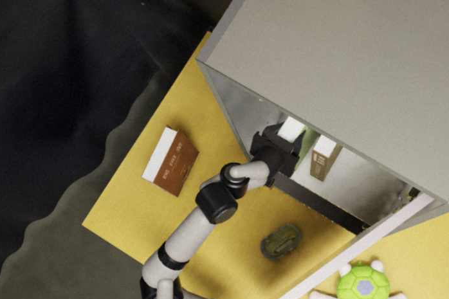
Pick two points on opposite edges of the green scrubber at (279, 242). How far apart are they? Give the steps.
True size: about 13.9 cm
Opposite edges: (262, 254), (298, 230)
Apparent size = sqrt((298 - 262)^2 + (254 - 230)^2) = 43 px
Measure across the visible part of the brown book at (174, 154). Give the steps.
True size: about 17.3 cm
Opposite edges: (158, 187), (184, 135)
Apparent size = sqrt((184 - 158)^2 + (187 - 135)^2) = 58 px
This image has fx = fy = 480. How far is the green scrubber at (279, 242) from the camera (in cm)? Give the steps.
Distance = focal length * true size / apparent size = 480 * 13.9 / 43 = 155.2 cm
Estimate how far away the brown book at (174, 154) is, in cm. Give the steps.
Distance = focal length * true size / apparent size = 480 * 17.3 / 58 = 143.2 cm
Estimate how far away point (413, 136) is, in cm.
61.9
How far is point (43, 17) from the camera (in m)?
1.591
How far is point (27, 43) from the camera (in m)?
1.608
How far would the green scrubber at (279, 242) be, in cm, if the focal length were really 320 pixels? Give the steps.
Distance = focal length * true size / apparent size = 320 * 13.9 / 43 = 103.4 cm
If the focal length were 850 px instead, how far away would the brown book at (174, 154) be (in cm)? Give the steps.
Distance = focal length * true size / apparent size = 850 * 17.3 / 58 = 253.5 cm
